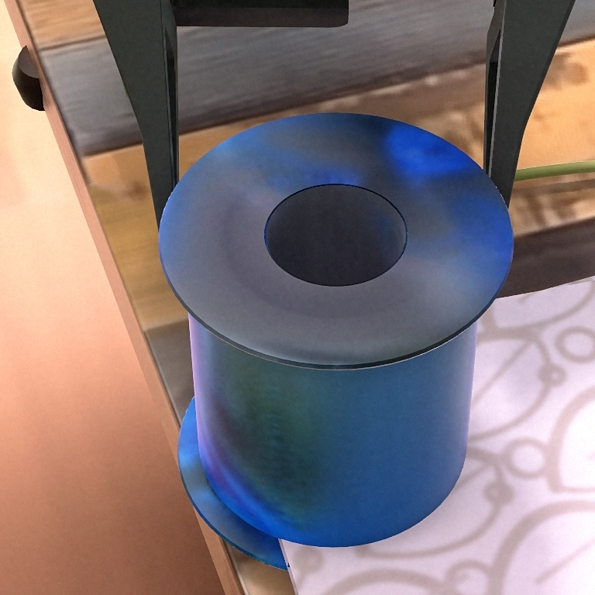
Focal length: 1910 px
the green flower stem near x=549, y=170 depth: 61.8 cm
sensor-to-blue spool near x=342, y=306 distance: 46.1 cm
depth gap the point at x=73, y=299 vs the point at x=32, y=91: 82.9 cm
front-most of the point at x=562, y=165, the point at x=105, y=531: the point at x=562, y=165
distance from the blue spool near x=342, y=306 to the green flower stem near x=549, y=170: 17.7 cm
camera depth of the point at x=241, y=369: 47.2 cm
